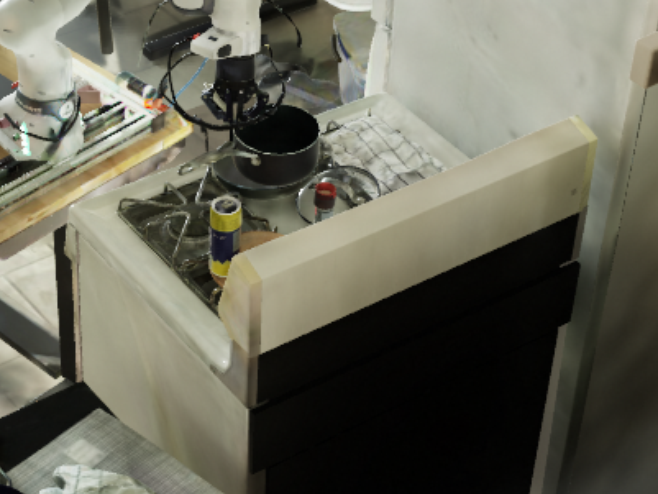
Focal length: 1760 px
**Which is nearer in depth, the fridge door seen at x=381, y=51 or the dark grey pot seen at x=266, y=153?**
Should be the dark grey pot.

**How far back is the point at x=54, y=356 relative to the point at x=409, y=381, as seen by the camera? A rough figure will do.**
Close to 1.0 metres.

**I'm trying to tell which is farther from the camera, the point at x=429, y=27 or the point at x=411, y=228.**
I think the point at x=429, y=27.

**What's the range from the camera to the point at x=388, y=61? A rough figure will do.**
3.7 metres.

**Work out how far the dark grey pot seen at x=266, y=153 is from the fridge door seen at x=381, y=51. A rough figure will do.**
Somewhere around 0.6 metres.

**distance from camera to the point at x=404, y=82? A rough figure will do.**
I'd estimate 3.7 metres.

